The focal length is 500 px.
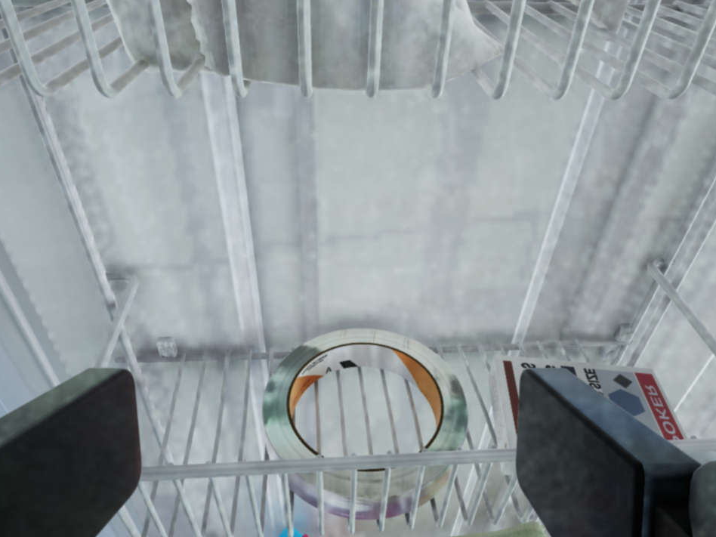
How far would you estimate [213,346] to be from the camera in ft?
1.004

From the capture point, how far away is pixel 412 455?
180mm

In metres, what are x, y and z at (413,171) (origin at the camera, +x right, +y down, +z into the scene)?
(0.028, -0.048, 0.249)

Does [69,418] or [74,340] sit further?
[74,340]

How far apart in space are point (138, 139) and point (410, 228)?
14.0cm

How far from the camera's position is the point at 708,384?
387 mm

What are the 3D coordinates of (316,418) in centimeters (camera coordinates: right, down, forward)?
(-2.2, 8.0, 26.7)

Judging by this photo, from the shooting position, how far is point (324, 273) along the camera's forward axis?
11.19 inches

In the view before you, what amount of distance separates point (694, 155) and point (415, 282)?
156 mm

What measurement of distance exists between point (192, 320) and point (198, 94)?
134mm

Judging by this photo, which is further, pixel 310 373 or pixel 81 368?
pixel 81 368

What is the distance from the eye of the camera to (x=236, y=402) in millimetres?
341

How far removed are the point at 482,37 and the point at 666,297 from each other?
216mm

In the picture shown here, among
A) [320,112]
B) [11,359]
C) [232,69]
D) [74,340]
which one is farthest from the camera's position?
[11,359]

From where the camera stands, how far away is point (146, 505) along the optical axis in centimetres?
18.9

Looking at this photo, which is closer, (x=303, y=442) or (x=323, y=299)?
(x=303, y=442)

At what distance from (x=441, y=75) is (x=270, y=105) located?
0.478 ft

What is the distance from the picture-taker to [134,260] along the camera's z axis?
0.863ft

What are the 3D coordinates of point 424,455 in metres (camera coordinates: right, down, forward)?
(0.024, 0.068, 0.181)

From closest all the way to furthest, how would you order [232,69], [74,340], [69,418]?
[69,418] → [232,69] → [74,340]

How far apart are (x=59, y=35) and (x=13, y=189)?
0.080 m

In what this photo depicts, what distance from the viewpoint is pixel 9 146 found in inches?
8.68

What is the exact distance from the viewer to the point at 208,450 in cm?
37.3
